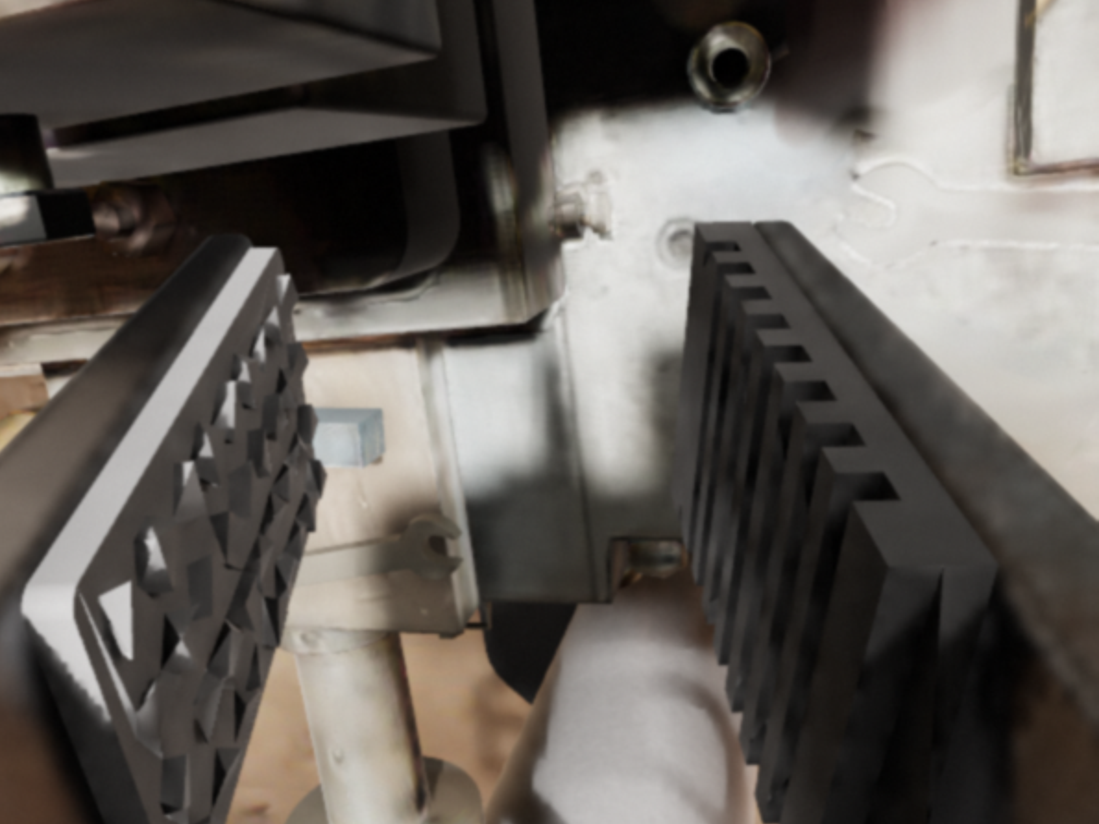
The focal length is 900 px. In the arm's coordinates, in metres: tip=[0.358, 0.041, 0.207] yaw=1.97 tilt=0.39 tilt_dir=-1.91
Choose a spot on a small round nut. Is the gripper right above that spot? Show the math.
Small round nut: pixel (743, 41)
Where the gripper would land: (702, 217)
Error right in the picture ≈ 0.008 m
Error up in the picture ≈ 0.040 m
Picture right, in the arm's axes = (cos(yaw), sin(yaw)) = (cos(1.97), sin(1.97)) = (-0.389, 0.921)
Picture up, in the arm's axes = (-sin(yaw), cos(yaw)) = (-0.921, -0.389)
Move = error right × picture right + error up × picture up = 0.008 × (-0.389, 0.921) + 0.040 × (-0.921, -0.389) = (-0.040, -0.008) m
New position = tip + move = (0.358, 0.041) + (-0.040, -0.008) = (0.318, 0.033) m
Length of the move = √((-0.040)² + (-0.008)²) = 0.041 m
Lined up (within 0.02 m)? 0.041 ≥ 0.02, so no
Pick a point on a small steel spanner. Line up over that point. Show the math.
Small steel spanner: pixel (322, 568)
Where the gripper would land: (702, 217)
Error right in the picture ≈ -0.106 m
Error up in the picture ≈ -0.101 m
Picture right, in the arm's axes = (cos(yaw), sin(yaw)) = (cos(1.97), sin(1.97)) = (-0.389, 0.921)
Picture up, in the arm's axes = (-sin(yaw), cos(yaw)) = (-0.921, -0.389)
Move = error right × picture right + error up × picture up = -0.106 × (-0.389, 0.921) + (-0.101) × (-0.921, -0.389) = (0.134, -0.058) m
New position = tip + move = (0.358, 0.041) + (0.134, -0.058) = (0.492, -0.017) m
Length of the move = √(0.134² + (-0.058)²) = 0.146 m
Already lined up (within 0.02 m)? 0.146 ≥ 0.02, so no
